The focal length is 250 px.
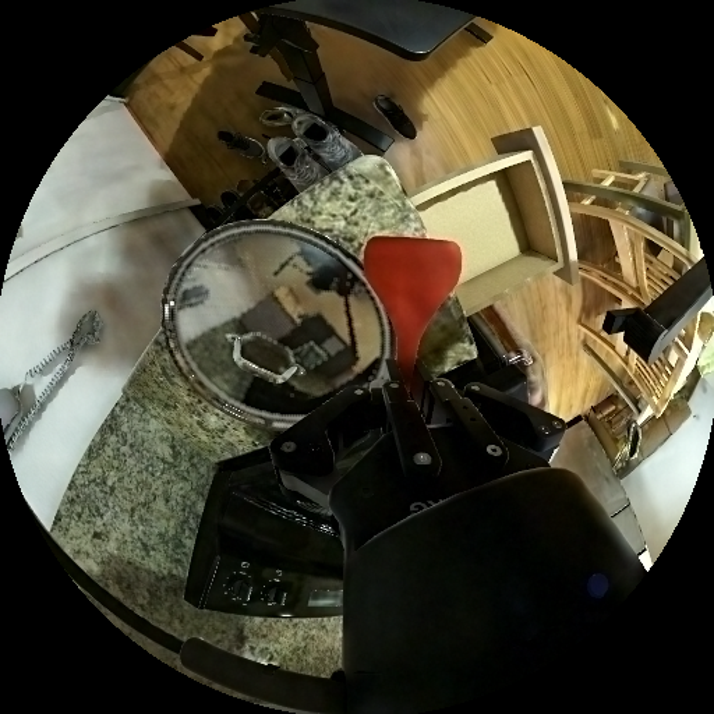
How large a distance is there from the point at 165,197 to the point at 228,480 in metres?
1.058

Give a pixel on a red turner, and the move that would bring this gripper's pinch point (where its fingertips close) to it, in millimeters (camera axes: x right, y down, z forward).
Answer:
(409, 286), offset (-2, -48, -41)

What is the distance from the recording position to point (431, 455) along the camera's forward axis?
0.072m

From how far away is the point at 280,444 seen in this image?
8.2 cm

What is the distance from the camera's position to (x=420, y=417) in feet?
0.298

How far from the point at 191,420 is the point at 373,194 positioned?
47.7 centimetres

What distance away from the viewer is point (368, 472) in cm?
7.5

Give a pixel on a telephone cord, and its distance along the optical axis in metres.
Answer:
(98,324), 0.335 metres

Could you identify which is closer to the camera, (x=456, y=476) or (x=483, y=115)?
(x=456, y=476)

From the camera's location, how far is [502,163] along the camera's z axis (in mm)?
199

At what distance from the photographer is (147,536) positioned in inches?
10.12

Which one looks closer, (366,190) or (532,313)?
(366,190)

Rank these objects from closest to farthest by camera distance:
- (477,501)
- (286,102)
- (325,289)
(477,501), (325,289), (286,102)

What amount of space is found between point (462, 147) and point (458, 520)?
4.067ft

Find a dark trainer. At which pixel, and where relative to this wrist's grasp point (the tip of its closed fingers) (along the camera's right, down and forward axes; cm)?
[226,135], offset (-58.2, -94.5, 48.2)

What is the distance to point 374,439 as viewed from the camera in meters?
0.322

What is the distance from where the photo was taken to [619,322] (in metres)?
0.097

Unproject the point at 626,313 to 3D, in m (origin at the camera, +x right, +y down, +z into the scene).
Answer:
(0.183, -0.030, 0.095)

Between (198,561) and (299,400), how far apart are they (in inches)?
15.56

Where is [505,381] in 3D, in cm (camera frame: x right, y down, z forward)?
(18.1, 3.0, 26.7)

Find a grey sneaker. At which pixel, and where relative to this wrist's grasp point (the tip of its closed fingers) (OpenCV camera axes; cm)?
(300, 170), offset (-18.2, -51.0, 35.7)
